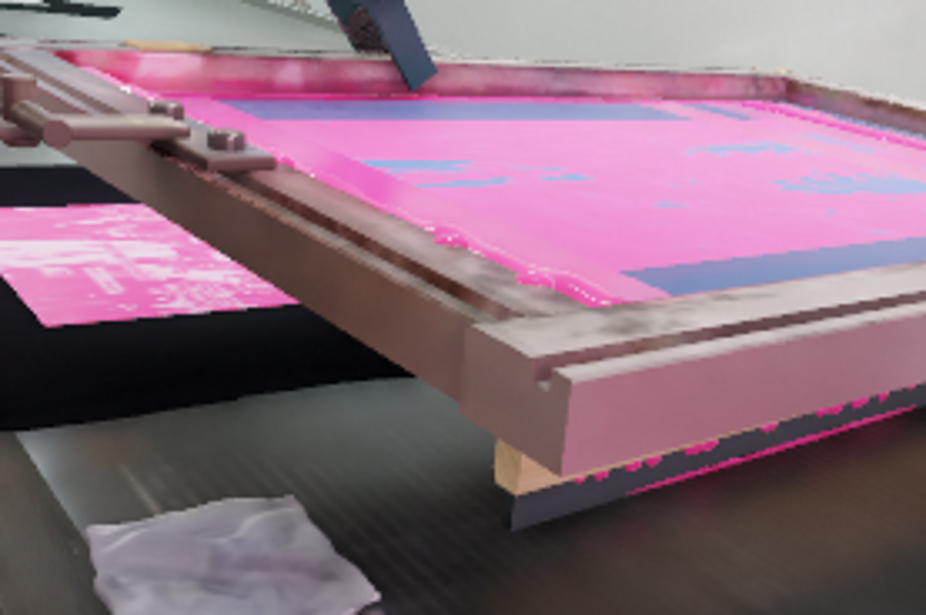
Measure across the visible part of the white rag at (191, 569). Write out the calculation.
Actual size ≈ 10.8 cm
Endpoints: (97, 575), (350, 561)
Apparent size = √((350 − 97)² + (575 − 561)²) = 253 px
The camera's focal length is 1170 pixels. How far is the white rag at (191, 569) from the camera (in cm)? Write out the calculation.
Distance = focal length × actual size ÷ apparent size = 1170 × 10.8 ÷ 253 = 49.9 cm
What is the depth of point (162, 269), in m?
0.93
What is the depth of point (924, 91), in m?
1.79
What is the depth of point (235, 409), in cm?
70.3
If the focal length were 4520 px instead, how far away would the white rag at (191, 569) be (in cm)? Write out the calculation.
Distance = focal length × actual size ÷ apparent size = 4520 × 10.8 ÷ 253 = 192.9 cm
